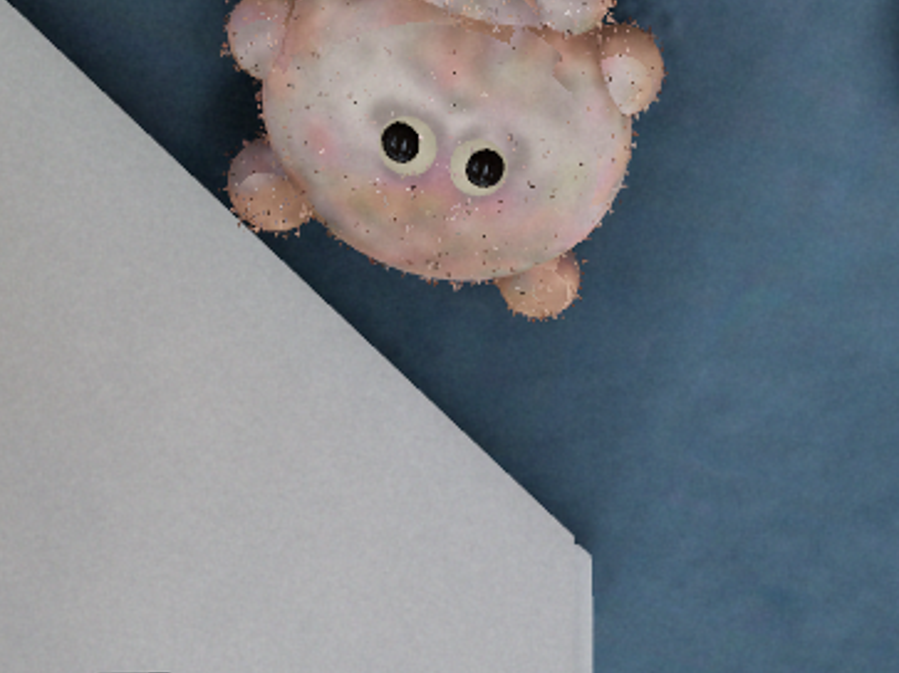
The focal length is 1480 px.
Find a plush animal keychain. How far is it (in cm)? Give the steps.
Pixel: (491, 147)
Endpoints: (225, 29), (628, 160)
Apparent size = √((628 - 225)² + (160 - 29)²) = 424 px
True size ≈ 7.3 cm
Depth = focal length · true size / apparent size = 1480 · 7.3 / 424 = 25.5 cm
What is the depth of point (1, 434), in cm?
22.5
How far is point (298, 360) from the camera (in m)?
0.304
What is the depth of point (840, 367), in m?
0.341
